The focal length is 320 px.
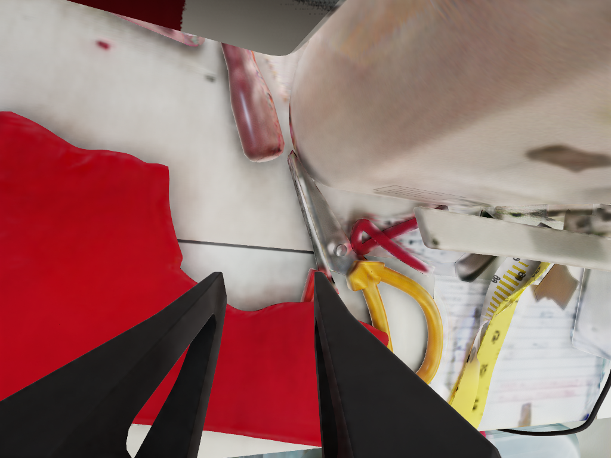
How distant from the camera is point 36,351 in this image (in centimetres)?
13.9

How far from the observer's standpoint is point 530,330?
24.3cm

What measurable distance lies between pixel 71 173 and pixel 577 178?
0.614ft

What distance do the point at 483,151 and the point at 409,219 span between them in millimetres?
125

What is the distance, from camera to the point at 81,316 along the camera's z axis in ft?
0.464

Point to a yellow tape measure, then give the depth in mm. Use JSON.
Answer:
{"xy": [507, 291], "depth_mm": 211}

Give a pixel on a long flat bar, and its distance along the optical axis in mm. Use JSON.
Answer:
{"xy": [460, 231], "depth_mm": 123}

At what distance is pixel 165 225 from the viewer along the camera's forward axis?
14.4 centimetres

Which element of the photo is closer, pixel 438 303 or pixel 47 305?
pixel 47 305

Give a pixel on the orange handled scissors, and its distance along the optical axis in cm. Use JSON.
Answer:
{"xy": [354, 265], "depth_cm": 18.9}

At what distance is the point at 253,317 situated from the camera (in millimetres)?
171

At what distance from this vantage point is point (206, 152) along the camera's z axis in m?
0.171

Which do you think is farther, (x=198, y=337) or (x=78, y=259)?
(x=78, y=259)

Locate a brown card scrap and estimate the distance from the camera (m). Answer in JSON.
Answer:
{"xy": [552, 281], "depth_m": 0.248}

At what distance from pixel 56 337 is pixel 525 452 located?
52.2cm

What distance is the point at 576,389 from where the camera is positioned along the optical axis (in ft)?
0.852

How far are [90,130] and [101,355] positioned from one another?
134mm

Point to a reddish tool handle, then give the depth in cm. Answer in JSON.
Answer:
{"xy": [255, 93], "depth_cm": 15.6}

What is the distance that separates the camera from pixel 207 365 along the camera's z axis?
9.7 centimetres

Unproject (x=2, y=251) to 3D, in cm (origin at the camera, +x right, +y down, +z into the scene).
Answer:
(-11.8, 0.9, 12.5)

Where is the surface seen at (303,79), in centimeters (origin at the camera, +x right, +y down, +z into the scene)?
(-0.1, -7.2, 15.5)

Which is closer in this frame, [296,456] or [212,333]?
[212,333]
